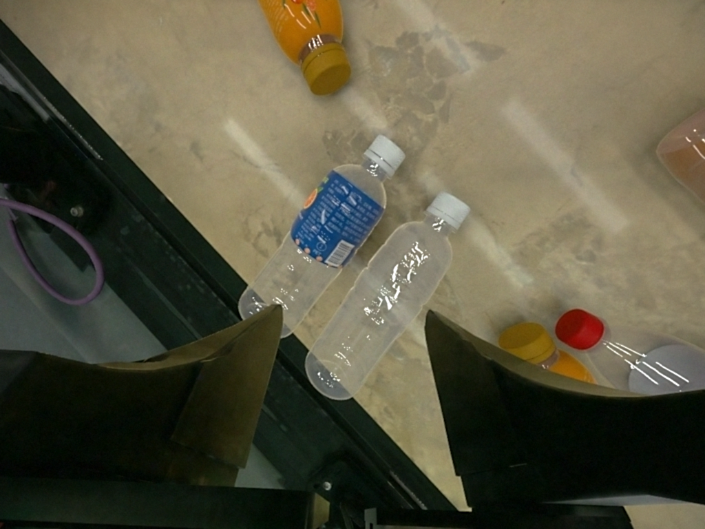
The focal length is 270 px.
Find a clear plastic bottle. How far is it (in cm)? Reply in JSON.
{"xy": [403, 285], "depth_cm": 21.7}
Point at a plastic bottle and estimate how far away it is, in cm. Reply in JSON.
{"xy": [361, 189], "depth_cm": 21.6}
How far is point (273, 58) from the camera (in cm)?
27.0
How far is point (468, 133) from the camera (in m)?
0.246
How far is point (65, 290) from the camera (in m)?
0.374
